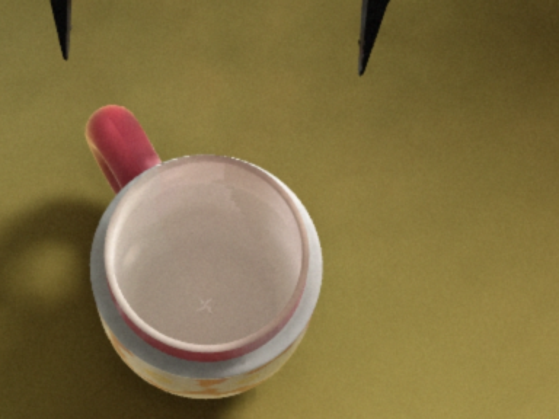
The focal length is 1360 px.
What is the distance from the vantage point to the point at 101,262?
525 mm

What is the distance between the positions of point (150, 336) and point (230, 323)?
0.10 metres

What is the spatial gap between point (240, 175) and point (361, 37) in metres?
0.08

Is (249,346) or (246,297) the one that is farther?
(246,297)

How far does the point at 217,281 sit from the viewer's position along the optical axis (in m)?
0.60

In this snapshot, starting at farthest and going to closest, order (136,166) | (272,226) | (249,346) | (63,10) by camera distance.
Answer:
(272,226), (136,166), (249,346), (63,10)

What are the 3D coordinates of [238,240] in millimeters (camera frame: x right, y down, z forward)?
(-19, 14, 605)

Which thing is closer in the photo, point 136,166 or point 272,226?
point 136,166

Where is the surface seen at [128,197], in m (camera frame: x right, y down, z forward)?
(-0.057, -0.005, 0.516)

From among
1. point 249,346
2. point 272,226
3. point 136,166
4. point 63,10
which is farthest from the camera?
point 272,226

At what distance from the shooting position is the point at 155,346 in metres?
0.52

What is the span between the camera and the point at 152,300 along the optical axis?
59.7 centimetres

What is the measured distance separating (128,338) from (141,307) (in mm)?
78

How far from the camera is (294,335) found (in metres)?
0.52

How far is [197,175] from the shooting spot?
0.54 m

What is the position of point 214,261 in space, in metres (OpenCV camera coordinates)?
(-0.029, 0.023, 0.605)

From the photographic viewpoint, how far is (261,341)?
510 millimetres

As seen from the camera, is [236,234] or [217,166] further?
[236,234]

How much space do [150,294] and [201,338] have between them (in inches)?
1.17

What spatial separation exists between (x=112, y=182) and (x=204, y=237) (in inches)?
1.95

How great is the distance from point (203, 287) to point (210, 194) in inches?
1.78

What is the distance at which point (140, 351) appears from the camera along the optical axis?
0.52 m

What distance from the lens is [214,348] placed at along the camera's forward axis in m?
0.50
